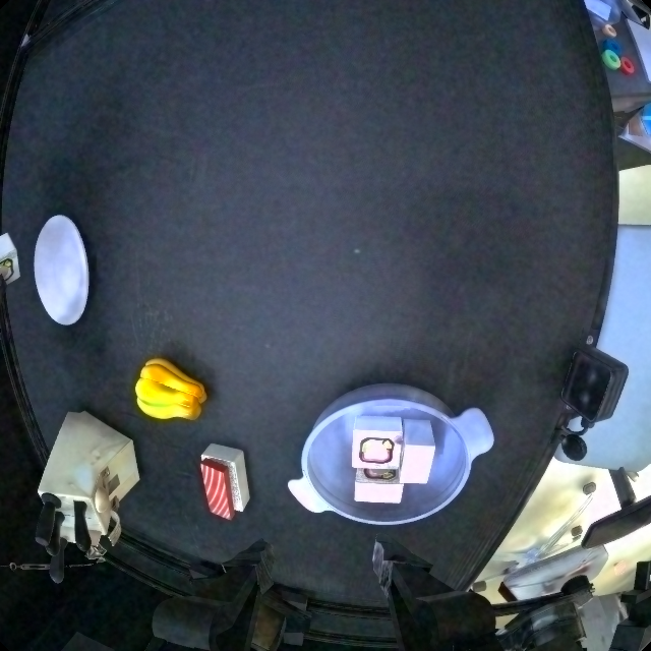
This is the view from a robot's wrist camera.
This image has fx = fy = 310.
how far do the fingers have to go forward to get to the knife located at (82, 532)
Report lengths in cm. Return JSON.
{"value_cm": 4.6}
how far do the fingers have to go forward to get to the white round plate located at (63, 247)
Report lengths in cm. Return JSON.
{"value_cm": 11.5}
how far do the fingers have to go forward to get to the white blocks located at (371, 490)
Report lengths in cm. Return JSON.
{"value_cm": 8.5}
how far do the fingers have to go forward to get to the white box located at (85, 465)
Report lengths in cm. Return JSON.
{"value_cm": 11.1}
how far do the fingers have to go forward to get to the surface at (328, 509)
Report lengths in cm. Return JSON.
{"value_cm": 8.6}
how far do the fingers have to go forward to get to the surface at (92, 194)
Report lengths in cm. Return JSON.
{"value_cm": 9.3}
